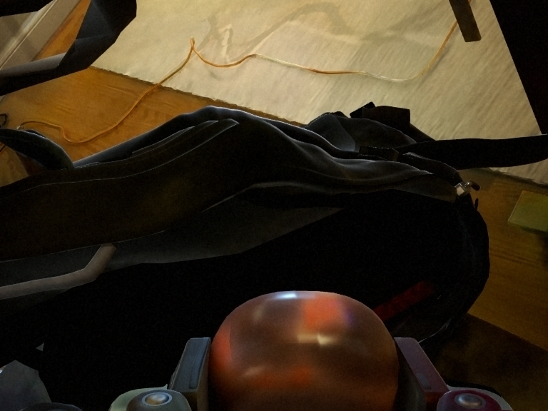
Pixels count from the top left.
Comparing the black backpack located at 126,210 and the red marker located at 407,295, the more distant object is the red marker.
A string stretched from the black backpack located at 126,210 to the red marker located at 407,295 would measure 31.2 cm.
Between the spot at pixel 66,270 and the spot at pixel 78,340, the distance is 29.4 cm.
By my estimate, the spot at pixel 66,270 is 29.2 cm from the camera.
The camera is separated from the spot at pixel 106,26 by 6.5 cm.
The direct distance between the spot at pixel 389,39 and the spot at pixel 7,337 works out to 155.4 cm.
The z-distance from the camera to the spot at pixel 7,337 is 45.2 cm.
